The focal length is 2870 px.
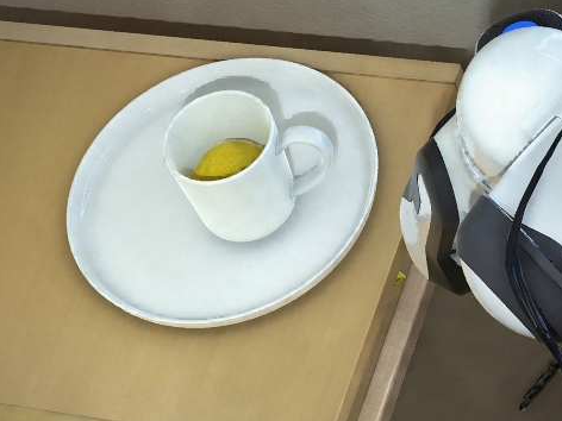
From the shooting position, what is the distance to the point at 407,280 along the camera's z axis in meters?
2.30

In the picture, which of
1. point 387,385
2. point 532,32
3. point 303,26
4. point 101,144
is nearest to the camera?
point 532,32

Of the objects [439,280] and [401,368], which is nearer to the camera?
[439,280]

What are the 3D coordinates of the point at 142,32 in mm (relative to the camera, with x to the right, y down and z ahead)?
(-129, -166, 2677)

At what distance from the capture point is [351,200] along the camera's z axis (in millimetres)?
2314

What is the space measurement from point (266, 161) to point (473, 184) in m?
0.37

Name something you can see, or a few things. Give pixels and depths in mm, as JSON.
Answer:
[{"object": "mug", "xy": [268, 181], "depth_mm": 2259}]

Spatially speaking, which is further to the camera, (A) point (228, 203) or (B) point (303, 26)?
(B) point (303, 26)

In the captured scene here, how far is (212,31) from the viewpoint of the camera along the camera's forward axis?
263.7cm

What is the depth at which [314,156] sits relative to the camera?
2351 mm

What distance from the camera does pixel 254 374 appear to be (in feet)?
7.38

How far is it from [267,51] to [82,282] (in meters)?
0.26

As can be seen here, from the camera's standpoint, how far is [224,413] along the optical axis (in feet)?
7.34

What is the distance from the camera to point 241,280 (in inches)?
90.48

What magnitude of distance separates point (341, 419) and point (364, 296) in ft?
0.35

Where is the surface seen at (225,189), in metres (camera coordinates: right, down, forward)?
(-0.043, -0.016, 2.240)

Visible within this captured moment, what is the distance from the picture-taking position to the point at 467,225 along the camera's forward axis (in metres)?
1.71

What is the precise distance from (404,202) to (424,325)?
1.171ft
